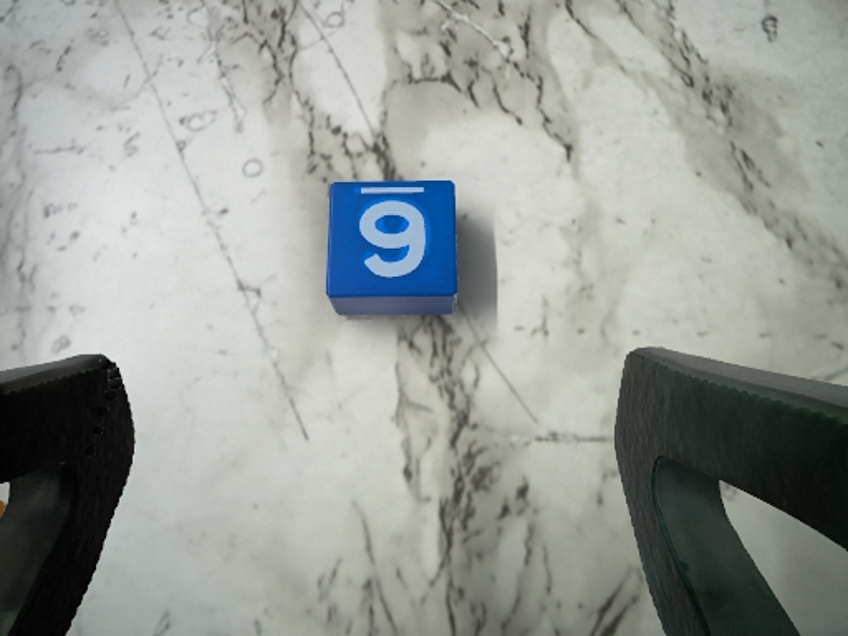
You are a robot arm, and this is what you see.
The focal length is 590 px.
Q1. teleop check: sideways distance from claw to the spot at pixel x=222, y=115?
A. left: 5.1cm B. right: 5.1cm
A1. A. left: 5.1cm

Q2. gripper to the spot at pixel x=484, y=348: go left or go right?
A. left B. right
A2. B. right

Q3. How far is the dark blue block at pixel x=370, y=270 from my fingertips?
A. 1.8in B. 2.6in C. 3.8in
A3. B. 2.6in

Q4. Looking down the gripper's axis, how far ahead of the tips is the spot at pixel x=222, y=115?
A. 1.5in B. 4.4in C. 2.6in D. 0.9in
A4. B. 4.4in

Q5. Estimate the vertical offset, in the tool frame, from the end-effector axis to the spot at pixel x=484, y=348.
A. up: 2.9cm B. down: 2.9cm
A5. B. down: 2.9cm

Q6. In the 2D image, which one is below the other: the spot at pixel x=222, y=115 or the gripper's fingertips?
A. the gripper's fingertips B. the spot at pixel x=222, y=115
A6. A. the gripper's fingertips

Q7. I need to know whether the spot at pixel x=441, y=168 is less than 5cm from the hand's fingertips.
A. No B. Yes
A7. A. No

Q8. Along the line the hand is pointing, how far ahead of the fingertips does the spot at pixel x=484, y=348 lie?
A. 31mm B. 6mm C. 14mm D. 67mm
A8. D. 67mm

